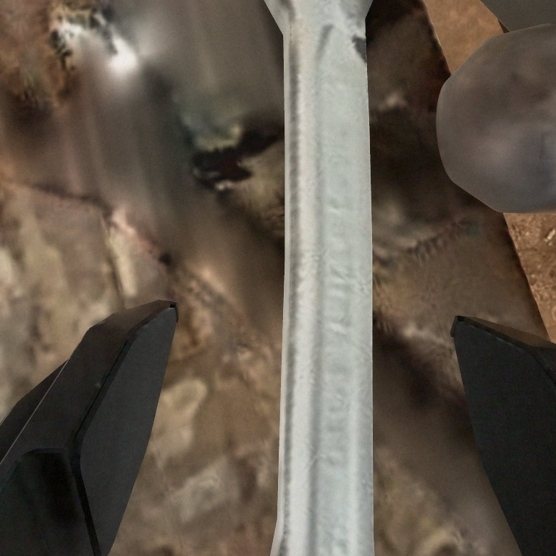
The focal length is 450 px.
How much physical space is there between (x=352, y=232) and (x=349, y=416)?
0.143 ft

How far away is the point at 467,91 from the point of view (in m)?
0.08

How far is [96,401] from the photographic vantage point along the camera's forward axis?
0.06 m

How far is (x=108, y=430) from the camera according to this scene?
2.66 inches

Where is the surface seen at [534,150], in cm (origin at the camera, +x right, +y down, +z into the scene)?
(4.4, -2.2, 7.8)

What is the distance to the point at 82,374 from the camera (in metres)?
0.07

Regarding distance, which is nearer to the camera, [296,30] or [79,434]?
[79,434]

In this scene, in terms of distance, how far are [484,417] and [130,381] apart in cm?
6.8

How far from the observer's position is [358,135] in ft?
0.38

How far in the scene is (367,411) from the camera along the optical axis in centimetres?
10.4

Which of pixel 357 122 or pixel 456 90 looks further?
pixel 357 122

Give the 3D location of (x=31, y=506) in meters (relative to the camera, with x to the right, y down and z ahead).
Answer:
(-0.032, 0.030, 0.058)

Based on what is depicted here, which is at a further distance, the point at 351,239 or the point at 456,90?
the point at 351,239

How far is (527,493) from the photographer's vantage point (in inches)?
2.90

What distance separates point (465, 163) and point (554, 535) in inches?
2.54

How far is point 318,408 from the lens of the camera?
0.341 feet

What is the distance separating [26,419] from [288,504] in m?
0.06

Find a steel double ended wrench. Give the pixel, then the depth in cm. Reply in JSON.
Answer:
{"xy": [327, 144], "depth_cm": 11.4}
